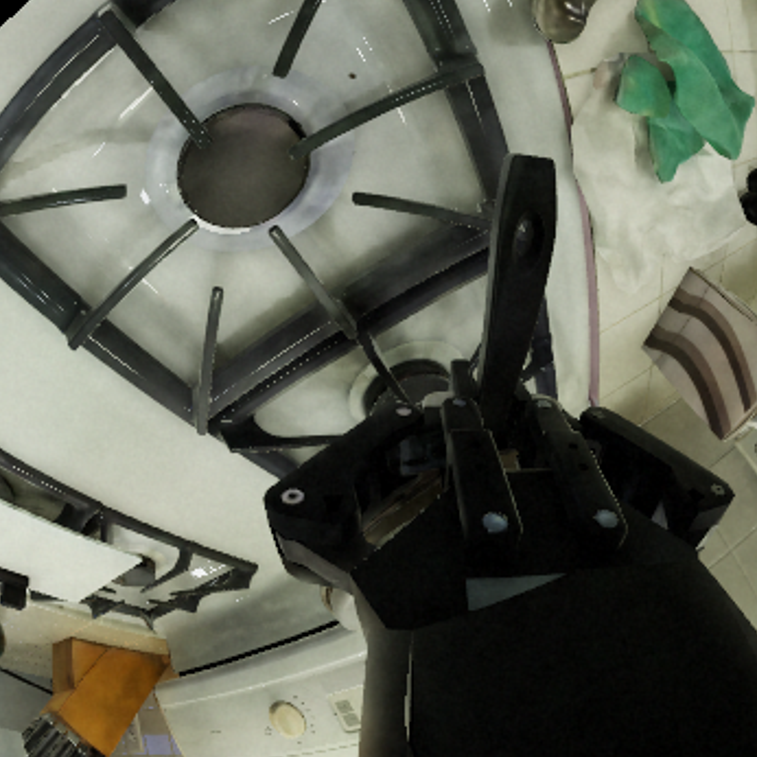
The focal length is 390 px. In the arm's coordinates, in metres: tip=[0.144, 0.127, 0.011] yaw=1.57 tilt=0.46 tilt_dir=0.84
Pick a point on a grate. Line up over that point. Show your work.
Grate: at (254, 445)
Where the gripper would land: (411, 285)
Error right in the picture ≈ -0.119 m
Error up in the picture ≈ -0.083 m
Picture right, in the arm's axes = (cos(yaw), sin(yaw)) = (cos(1.57), sin(1.57)) = (0.001, 1.000)
Picture up, in the arm's axes = (-sin(yaw), cos(yaw)) = (-1.000, 0.001)
Move = error right * picture right + error up * picture up = -0.119 * (0.001, 1.000) + (-0.083) * (-1.000, 0.001) = (0.083, -0.119) m
Target = tip + move = (0.144, 0.127) + (0.083, -0.119) = (0.227, 0.008) m
Length of the move = sqrt(0.083^2 + (-0.119)^2) = 0.145 m
Already lined up (within 0.02 m)? 0.145 >= 0.02, so no
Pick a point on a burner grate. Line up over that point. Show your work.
Burner grate: at (440, 36)
Where the gripper would land: (411, 285)
Error right in the picture ≈ 0.013 m
Error up in the picture ≈ 0.144 m
Picture right, in the arm's axes = (cos(yaw), sin(yaw)) = (cos(1.57), sin(1.57)) = (0.001, 1.000)
Picture up, in the arm's axes = (-sin(yaw), cos(yaw)) = (-1.000, 0.001)
Move = error right * picture right + error up * picture up = 0.013 * (0.001, 1.000) + 0.144 * (-1.000, 0.001) = (-0.144, 0.013) m
Target = tip + move = (0.144, 0.127) + (-0.144, 0.013) = (0.000, 0.140) m
Length of the move = sqrt((-0.144)^2 + 0.013^2) = 0.145 m
Already lined up (within 0.02 m)? 0.145 >= 0.02, so no
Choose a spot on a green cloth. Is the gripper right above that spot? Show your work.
Green cloth: at (692, 99)
Where the gripper would land: (411, 285)
Error right in the picture ≈ 0.145 m
Error up in the picture ≈ 0.141 m
Picture right, in the arm's axes = (cos(yaw), sin(yaw)) = (cos(1.57), sin(1.57)) = (0.001, 1.000)
Picture up, in the arm's axes = (-sin(yaw), cos(yaw)) = (-1.000, 0.001)
Move = error right * picture right + error up * picture up = 0.145 * (0.001, 1.000) + 0.141 * (-1.000, 0.001) = (-0.141, 0.145) m
Target = tip + move = (0.144, 0.127) + (-0.141, 0.145) = (0.003, 0.272) m
Length of the move = sqrt((-0.141)^2 + 0.145^2) = 0.202 m
Lined up (within 0.02 m)? 0.202 >= 0.02, so no
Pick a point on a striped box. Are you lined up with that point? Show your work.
Striped box: at (701, 324)
Where the gripper would land: (411, 285)
Error right in the picture ≈ 0.267 m
Error up in the picture ≈ -0.038 m
Picture right, in the arm's axes = (cos(yaw), sin(yaw)) = (cos(1.57), sin(1.57)) = (0.001, 1.000)
Picture up, in the arm's axes = (-sin(yaw), cos(yaw)) = (-1.000, 0.001)
Move = error right * picture right + error up * picture up = 0.267 * (0.001, 1.000) + (-0.038) * (-1.000, 0.001) = (0.038, 0.267) m
Target = tip + move = (0.144, 0.127) + (0.038, 0.267) = (0.182, 0.394) m
Length of the move = sqrt(0.038^2 + 0.267^2) = 0.270 m
Lined up (within 0.02 m)? 0.270 >= 0.02, so no
